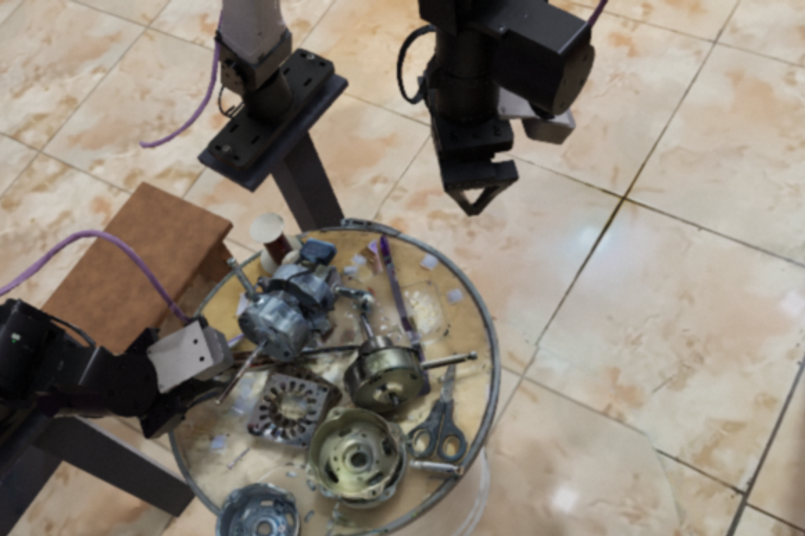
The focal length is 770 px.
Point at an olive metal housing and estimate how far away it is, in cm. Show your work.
Position in the image: (337, 449)
Opposite edges: (334, 494), (374, 414)
Apparent span = √((374 - 334)² + (494 - 414)²) = 89 px
Real span ≈ 9.0 cm
Depth = focal length · real span / apparent span = 770 · 9.0 / 89 = 77.9 cm
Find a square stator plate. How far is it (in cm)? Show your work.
Position in the image: (267, 425)
Opposite edges: (276, 444), (301, 379)
Apparent span = √((301 - 276)² + (444 - 379)²) = 70 px
Real span ≈ 7.6 cm
Depth = focal length · real span / apparent span = 770 · 7.6 / 70 = 83.6 cm
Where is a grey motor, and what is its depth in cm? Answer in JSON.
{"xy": [287, 311], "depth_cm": 82.6}
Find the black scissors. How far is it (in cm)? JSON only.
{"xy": [444, 400], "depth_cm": 83.2}
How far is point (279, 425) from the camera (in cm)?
84.6
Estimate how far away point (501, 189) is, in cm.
70.9
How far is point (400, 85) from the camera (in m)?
0.669
